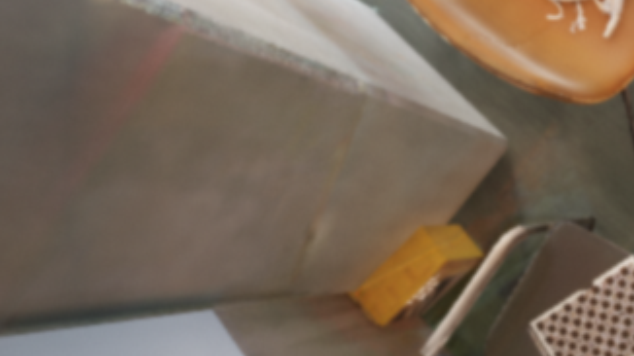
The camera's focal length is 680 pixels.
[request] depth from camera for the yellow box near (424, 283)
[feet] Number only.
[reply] 6.4
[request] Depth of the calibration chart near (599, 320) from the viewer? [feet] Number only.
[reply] 4.9
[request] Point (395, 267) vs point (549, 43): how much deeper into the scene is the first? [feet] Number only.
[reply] 2.2
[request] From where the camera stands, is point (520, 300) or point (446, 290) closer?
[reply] point (520, 300)
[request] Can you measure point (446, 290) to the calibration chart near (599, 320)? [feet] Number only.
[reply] 2.4
